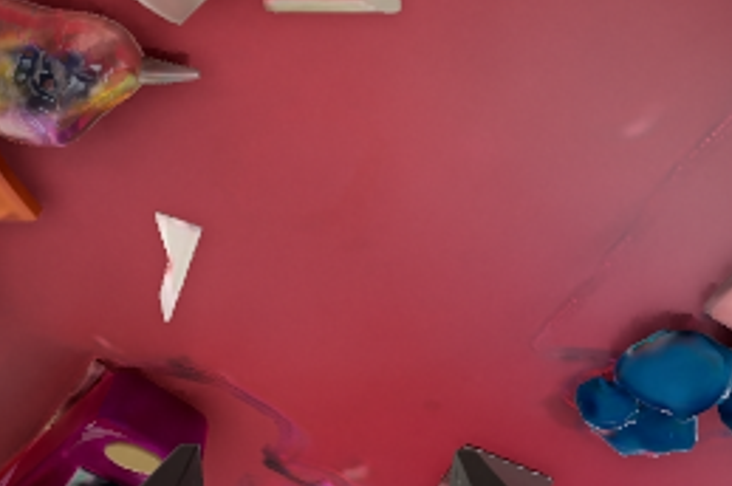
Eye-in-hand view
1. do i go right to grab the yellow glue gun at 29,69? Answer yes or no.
no
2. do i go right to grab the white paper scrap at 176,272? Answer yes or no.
no
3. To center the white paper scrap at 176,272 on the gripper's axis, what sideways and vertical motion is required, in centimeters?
5.8 centimeters to the left, 4.9 centimeters down
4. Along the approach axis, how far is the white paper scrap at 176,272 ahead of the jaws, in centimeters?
14.5 centimeters
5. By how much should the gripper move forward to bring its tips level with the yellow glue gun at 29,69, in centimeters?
12.8 centimeters
